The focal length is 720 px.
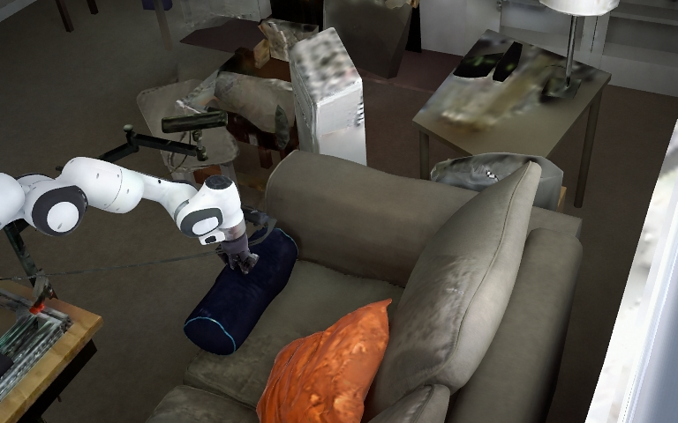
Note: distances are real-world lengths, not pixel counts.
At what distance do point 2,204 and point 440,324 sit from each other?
0.955 m

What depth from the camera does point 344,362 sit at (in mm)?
1679

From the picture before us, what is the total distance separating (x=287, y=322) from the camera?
213.3 cm

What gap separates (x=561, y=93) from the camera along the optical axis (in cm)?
262.4

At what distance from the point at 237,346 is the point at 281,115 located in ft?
3.072

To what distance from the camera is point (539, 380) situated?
1642mm

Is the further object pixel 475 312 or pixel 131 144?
pixel 131 144

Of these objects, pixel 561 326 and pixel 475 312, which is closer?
pixel 475 312

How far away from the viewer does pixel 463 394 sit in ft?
5.260

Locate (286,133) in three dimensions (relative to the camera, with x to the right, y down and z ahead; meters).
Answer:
(-0.193, -0.287, 2.647)

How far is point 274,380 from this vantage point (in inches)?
72.69

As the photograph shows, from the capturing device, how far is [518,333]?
1696 mm

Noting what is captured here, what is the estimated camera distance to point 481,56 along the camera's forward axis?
2837 millimetres

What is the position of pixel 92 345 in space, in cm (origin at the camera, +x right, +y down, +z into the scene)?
(-64.1, 34.9, 187.3)

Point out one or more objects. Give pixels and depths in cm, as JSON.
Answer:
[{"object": "dark blue cylindrical bolster pillow", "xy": [220, 332], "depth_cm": 197.3}, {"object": "orange pillow", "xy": [316, 364], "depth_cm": 172.8}, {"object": "cushion", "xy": [472, 301], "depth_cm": 157.2}]

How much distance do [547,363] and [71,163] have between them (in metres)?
1.199

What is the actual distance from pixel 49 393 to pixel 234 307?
20.17 inches

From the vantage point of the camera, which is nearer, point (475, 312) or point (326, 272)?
point (475, 312)
